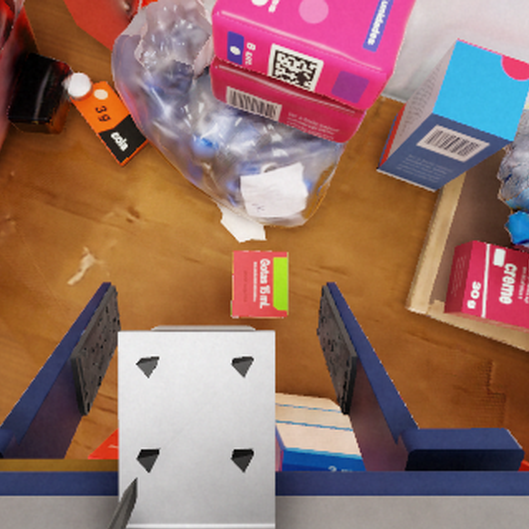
[request] Robot, how far are your fingertips from the blue box near x=445, y=116? [cm] Round it.
[reply] 18 cm
[request] To get the pink pad pack near x=256, y=97 straight ahead of the gripper, up or down in its camera view?
[reply] up
[request] Along the hand's up/down axis, how far is the orange black glue pack near x=120, y=133 from the gripper's pointing line? [cm] Round it.
[reply] 5 cm up
[request] gripper axis vs point x=224, y=262: inside 2.1 cm?
[reply] no
[request] gripper has to go right for the orange black glue pack near x=120, y=133?
[reply] no
[request] Say whether I should move up or down, in my camera's view, to point at point x=513, y=204.
[reply] up
[request] What's the forward offset of point x=224, y=262 from the fingertips along the tool axis? [cm] Round it.
[reply] 15 cm
